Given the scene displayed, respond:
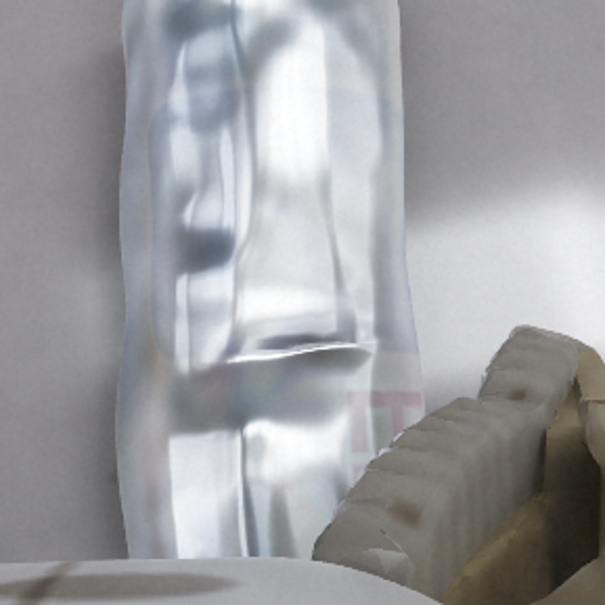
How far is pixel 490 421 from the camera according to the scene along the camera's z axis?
13.3cm

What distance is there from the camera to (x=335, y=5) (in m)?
0.20

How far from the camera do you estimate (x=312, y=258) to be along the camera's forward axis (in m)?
0.20

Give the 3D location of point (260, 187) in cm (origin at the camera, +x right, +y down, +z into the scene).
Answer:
(-0.7, -1.9, 19.6)

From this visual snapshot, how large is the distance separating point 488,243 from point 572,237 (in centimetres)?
1.7

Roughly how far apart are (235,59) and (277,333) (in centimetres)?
4.6

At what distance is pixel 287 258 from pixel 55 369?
0.229 ft

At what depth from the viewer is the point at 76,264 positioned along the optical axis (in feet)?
0.81

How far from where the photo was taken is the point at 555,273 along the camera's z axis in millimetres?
245

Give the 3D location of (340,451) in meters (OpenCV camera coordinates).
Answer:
(0.006, 0.023, 0.192)

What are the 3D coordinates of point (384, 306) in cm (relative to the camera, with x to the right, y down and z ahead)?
(1.4, 0.1, 20.3)

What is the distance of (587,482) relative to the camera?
0.462 feet

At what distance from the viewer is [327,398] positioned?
0.635 feet

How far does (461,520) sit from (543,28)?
0.16 metres

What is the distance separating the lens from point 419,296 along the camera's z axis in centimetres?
24.4

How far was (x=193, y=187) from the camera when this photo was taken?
20.0 cm
